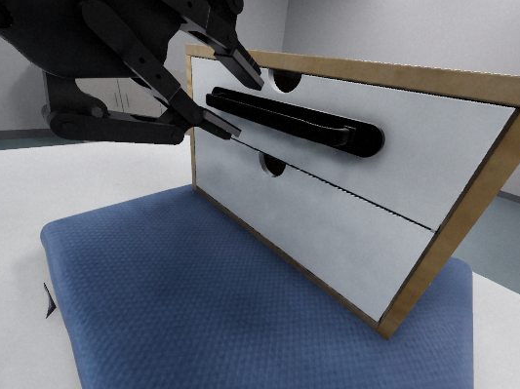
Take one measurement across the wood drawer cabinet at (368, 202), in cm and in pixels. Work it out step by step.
Actual span ~ 21.8 cm
Opposite edges: (357, 317), (382, 62)
Apparent span = sqrt((382 - 357)**2 + (317 - 62)**2) = 256 px
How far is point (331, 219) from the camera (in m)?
0.195
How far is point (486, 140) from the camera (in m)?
0.114
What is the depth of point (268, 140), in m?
0.219
